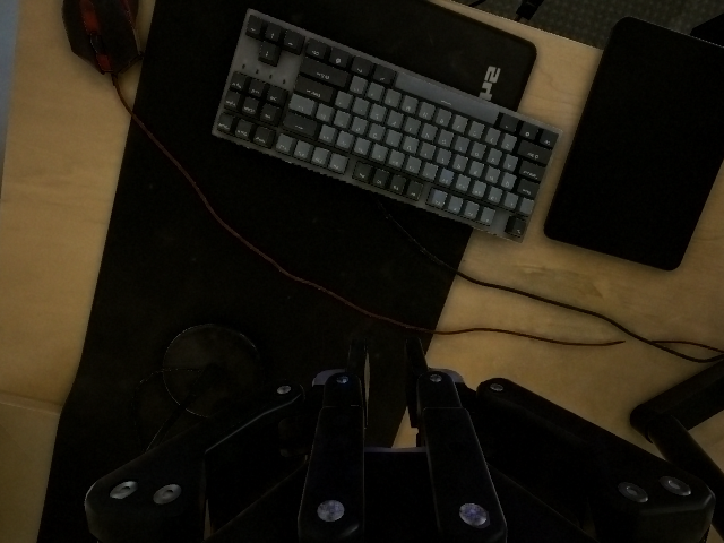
Operator: Given the surface at (653, 79) and the surface at (263, 491), return the one farther from the camera.
A. the surface at (653, 79) B. the surface at (263, 491)
Robot: A.
Operator: Compute the depth of the surface at (362, 184) in camera coordinates.
A. 19.6 cm B. 86.3 cm C. 181.0 cm D. 41.1 cm
Robot: D.
Operator: Given the surface at (414, 389) and the surface at (484, 487), return the one closer to the camera.
A. the surface at (414, 389) B. the surface at (484, 487)
Robot: B.
